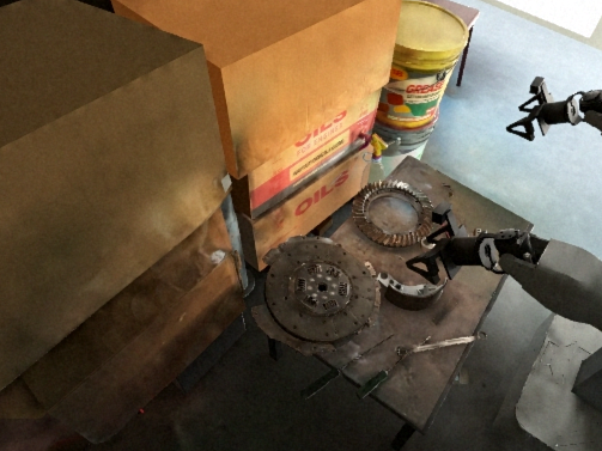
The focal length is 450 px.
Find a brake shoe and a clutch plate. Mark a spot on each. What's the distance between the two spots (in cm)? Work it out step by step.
Brake shoe: at (408, 298), depth ≈ 126.3 cm
Clutch plate: at (308, 315), depth ≈ 116.9 cm
Difference across the image ≈ 27.2 cm
Depth difference = 126.3 - 116.9 = 9.4 cm
Straight-line distance = √(difference across the image² + depth difference²) = √(27.2² + 9.4²) = 28.8 cm
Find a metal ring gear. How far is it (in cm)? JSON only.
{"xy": [384, 236], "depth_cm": 142.0}
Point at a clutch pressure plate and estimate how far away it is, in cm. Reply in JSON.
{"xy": [269, 323], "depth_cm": 114.5}
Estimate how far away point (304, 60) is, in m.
1.143
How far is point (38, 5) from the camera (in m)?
0.813
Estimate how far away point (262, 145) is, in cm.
120.1
